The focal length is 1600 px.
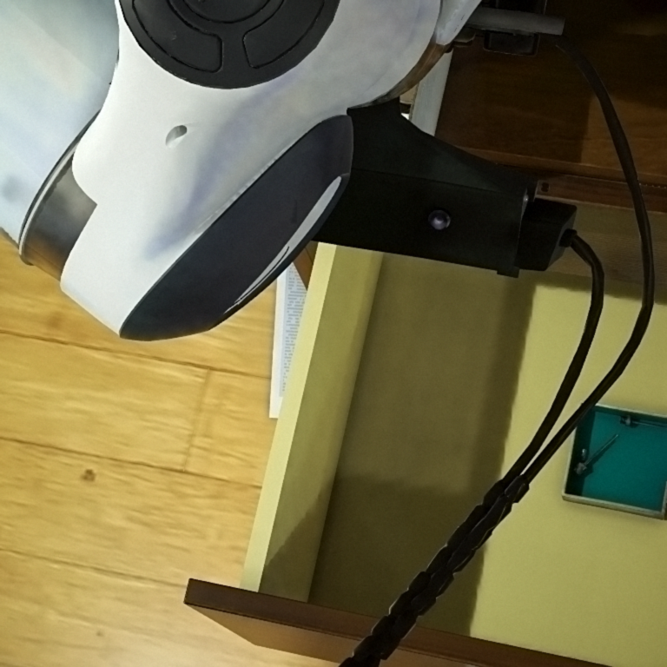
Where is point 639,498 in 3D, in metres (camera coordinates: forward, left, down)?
(1.135, -0.217, 0.117)

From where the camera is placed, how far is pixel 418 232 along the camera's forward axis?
65.3 centimetres

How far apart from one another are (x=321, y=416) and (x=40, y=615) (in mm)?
992

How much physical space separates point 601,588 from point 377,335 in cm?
24.8

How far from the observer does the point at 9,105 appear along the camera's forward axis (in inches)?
20.69

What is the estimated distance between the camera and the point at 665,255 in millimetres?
917

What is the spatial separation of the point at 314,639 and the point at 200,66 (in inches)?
23.41

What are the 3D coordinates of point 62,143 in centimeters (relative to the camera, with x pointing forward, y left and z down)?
(52.4, 8.9, -6.2)

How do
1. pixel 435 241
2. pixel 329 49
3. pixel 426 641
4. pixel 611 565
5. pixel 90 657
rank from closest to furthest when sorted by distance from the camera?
pixel 329 49
pixel 435 241
pixel 426 641
pixel 611 565
pixel 90 657

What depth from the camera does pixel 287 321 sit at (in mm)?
2018

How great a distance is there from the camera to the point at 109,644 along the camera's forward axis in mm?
1948

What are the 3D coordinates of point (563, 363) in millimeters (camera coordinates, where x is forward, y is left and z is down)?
(1174, -168, 22)

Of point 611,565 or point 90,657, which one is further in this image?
point 90,657

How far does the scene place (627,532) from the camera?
3.712ft

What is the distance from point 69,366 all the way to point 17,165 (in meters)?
1.55

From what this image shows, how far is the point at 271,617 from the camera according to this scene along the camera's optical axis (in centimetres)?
95.1

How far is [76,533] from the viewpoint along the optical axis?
199.6cm

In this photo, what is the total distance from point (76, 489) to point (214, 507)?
179 mm

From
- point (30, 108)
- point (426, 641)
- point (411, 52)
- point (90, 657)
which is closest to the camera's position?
point (30, 108)

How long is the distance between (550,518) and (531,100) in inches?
14.80

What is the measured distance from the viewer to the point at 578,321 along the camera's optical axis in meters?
1.18

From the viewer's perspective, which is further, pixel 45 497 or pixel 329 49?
pixel 45 497

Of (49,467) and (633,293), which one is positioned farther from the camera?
(49,467)
